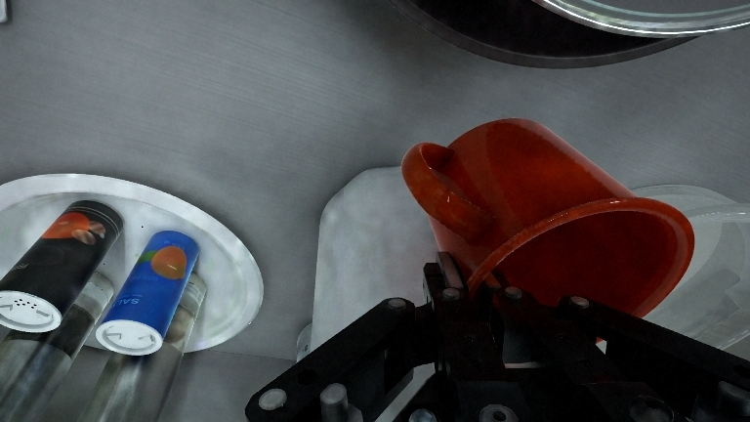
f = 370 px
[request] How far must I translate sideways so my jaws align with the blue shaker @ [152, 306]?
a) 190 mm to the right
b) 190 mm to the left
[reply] b
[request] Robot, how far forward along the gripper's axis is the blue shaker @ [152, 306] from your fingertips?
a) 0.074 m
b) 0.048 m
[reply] a
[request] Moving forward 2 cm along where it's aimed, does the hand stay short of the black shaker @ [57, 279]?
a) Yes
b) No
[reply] a
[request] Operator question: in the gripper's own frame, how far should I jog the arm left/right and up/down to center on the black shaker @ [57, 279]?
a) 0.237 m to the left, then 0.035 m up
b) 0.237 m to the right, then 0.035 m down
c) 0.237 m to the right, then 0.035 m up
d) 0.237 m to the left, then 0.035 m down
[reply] d
